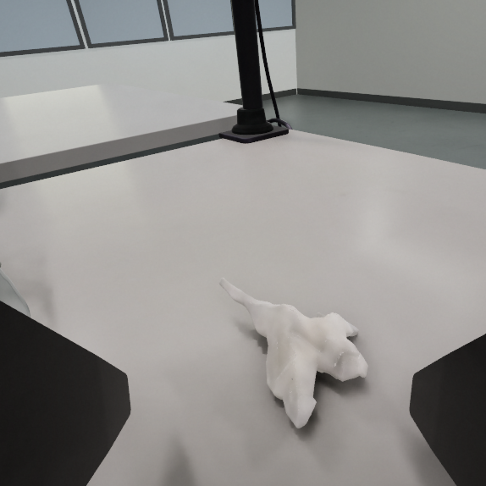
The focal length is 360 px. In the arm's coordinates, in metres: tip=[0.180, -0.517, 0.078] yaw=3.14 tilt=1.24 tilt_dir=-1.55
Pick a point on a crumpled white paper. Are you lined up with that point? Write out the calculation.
Crumpled white paper: at (300, 339)
Where the gripper would land, going straight down: (278, 464)
Offset right in the image ≈ 0.011 m
Offset up in the image ≈ 0.033 m
Image right, in the arm's axes = (cos(yaw), sin(yaw)) = (cos(3.14), sin(3.14)) = (-1.000, 0.002)
Image up, in the arm's axes = (-sin(yaw), cos(yaw)) = (-0.002, -1.000)
Move = offset right * image right + offset up * image up = 0.011 * (-1.000, 0.002) + 0.033 * (-0.002, -1.000) = (-0.011, -0.033) m
Target = tip + move = (0.180, -0.517) + (-0.011, -0.033) = (0.169, -0.550) m
Length of the move = sqrt((-0.011)^2 + (-0.033)^2) = 0.035 m
Lined up (within 0.02 m)? 0.035 >= 0.02, so no
